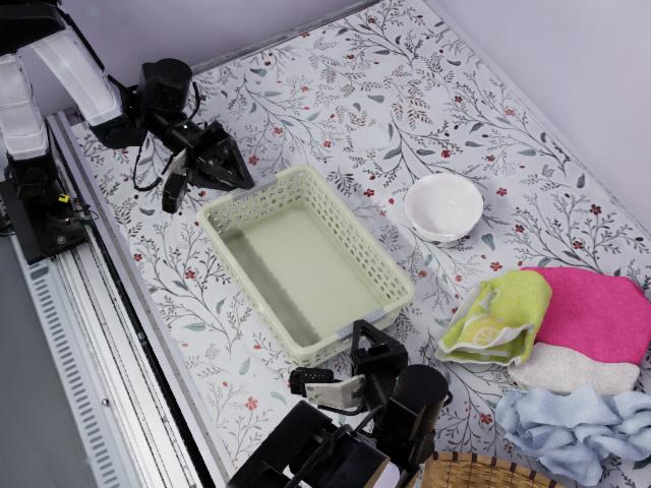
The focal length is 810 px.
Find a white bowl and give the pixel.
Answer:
(451, 212)

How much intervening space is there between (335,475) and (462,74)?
0.963 metres

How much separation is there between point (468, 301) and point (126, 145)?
556 mm

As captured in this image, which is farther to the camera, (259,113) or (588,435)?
(259,113)

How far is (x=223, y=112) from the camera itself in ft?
4.717

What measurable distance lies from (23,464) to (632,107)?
3.232 ft

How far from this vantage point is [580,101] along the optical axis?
1.278 meters

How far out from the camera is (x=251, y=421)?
110.8 centimetres

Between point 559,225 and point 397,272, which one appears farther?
point 559,225

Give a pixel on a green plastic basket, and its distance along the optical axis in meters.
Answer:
(321, 270), 1.214 meters

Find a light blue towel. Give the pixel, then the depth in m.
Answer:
(551, 437), 1.015 m

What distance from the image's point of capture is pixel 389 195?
1309 mm

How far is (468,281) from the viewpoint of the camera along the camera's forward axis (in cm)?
120.9

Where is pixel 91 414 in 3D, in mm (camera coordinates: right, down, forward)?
(-326, 237, 1126)

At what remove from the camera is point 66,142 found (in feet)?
4.682

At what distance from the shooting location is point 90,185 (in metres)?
1.368

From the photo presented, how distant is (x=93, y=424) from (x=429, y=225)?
1.885 ft

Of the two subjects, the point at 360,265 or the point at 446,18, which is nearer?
the point at 360,265

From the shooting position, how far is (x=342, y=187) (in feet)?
4.347

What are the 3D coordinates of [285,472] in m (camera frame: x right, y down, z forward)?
(-0.053, 0.300, 1.065)
